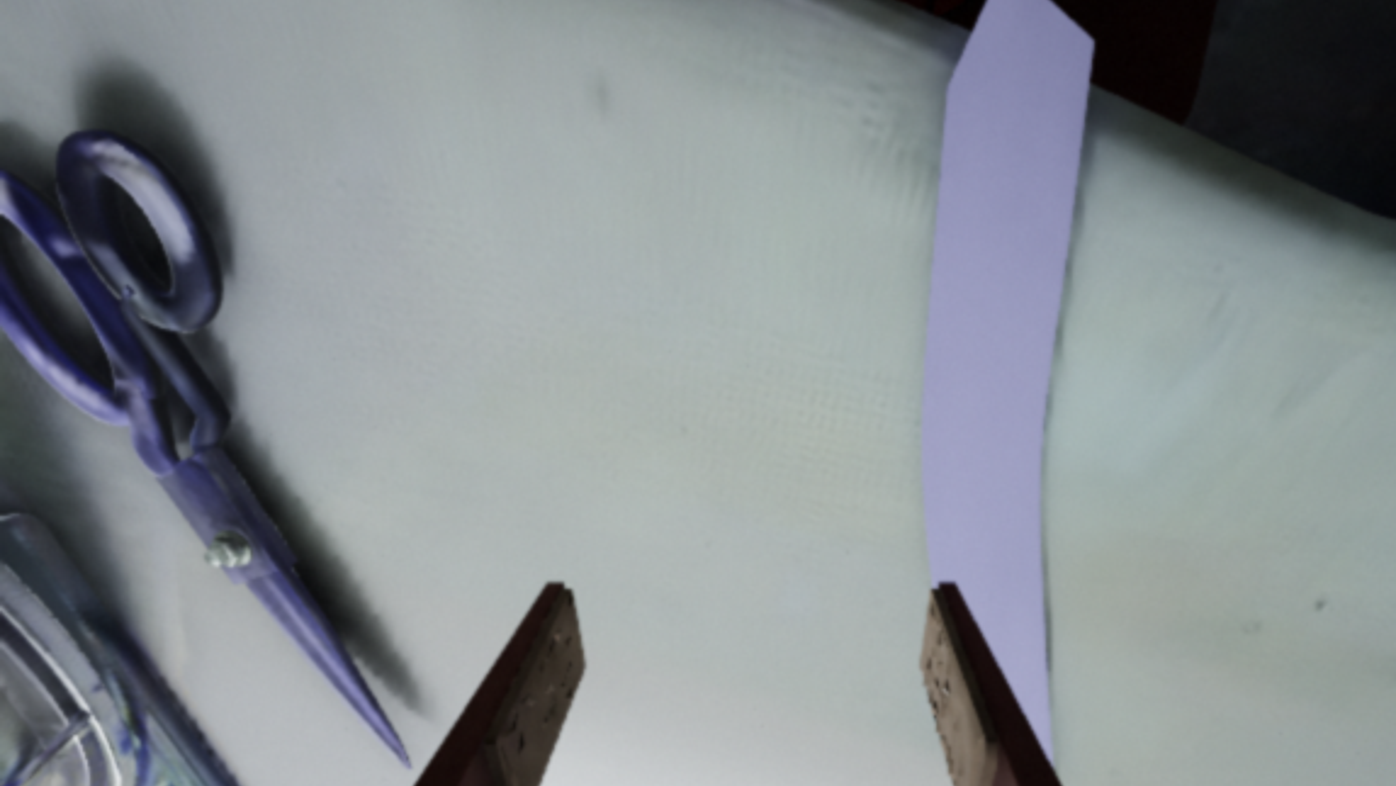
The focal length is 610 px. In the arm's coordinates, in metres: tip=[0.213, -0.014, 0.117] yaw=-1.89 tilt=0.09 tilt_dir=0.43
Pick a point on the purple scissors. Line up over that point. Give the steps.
Purple scissors: pixel (91, 268)
Going straight down, the gripper lands at: (776, 479)
Gap right in the picture: about -0.210 m
Gap up in the picture: about 0.069 m
Picture right, in the arm's axes = (cos(yaw), sin(yaw)) = (cos(-1.89), sin(-1.89)) = (-0.314, -0.949)
Picture up, in the arm's axes = (-sin(yaw), cos(yaw)) = (0.949, -0.314)
Move = gap right * picture right + gap up * picture up = -0.210 * (-0.314, -0.949) + 0.069 * (0.949, -0.314) = (0.131, 0.178) m
New position = tip + move = (0.213, -0.014) + (0.131, 0.178) = (0.344, 0.164) m
Distance to move = sqrt(0.131^2 + 0.178^2) = 0.221 m
Already lined up (within 0.02 m)? 0.221 >= 0.02, so no
